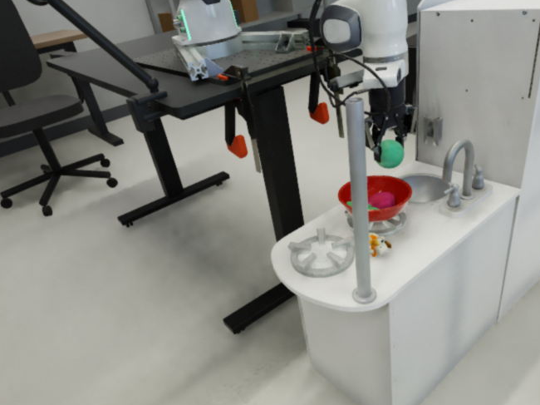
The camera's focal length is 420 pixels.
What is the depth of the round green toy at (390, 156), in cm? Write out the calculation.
Real size ≈ 6.4 cm
Opposite edges: (388, 168), (394, 139)
Size in pixels = √((394 - 388)² + (168 - 139)²) = 30 px
Depth = focal length · real size / size in pixels = 420 · 6.4 / 30 = 89.6 cm
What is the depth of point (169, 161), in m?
2.020
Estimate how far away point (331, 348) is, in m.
1.035
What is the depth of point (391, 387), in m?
0.898
